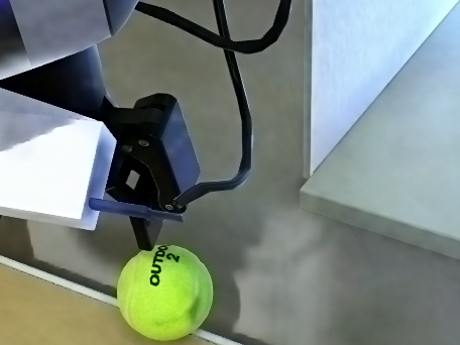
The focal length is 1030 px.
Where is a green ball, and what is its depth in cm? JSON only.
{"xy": [158, 297], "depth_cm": 68.5}
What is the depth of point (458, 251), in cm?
65.3
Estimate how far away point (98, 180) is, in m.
0.39
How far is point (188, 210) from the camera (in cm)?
81.5
